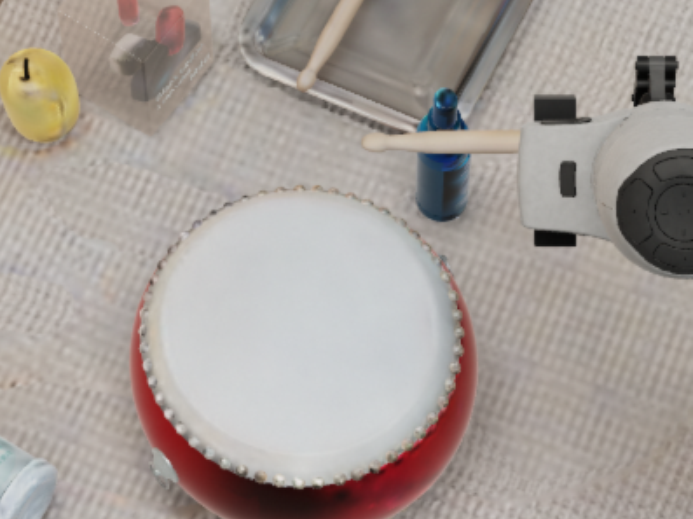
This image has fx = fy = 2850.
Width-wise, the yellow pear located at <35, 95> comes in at 0.06 metres.
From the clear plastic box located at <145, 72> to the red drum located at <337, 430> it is 0.32 metres.
